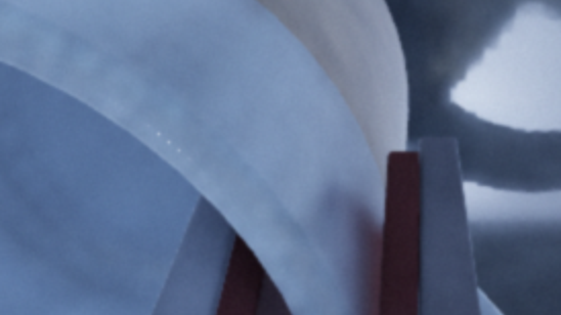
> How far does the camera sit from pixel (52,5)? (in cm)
6.6
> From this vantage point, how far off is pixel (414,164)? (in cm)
8.5
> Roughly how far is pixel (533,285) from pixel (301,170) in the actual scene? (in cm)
11.3
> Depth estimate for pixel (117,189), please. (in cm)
16.3
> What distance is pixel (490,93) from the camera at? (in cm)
16.2
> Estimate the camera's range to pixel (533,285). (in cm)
17.3
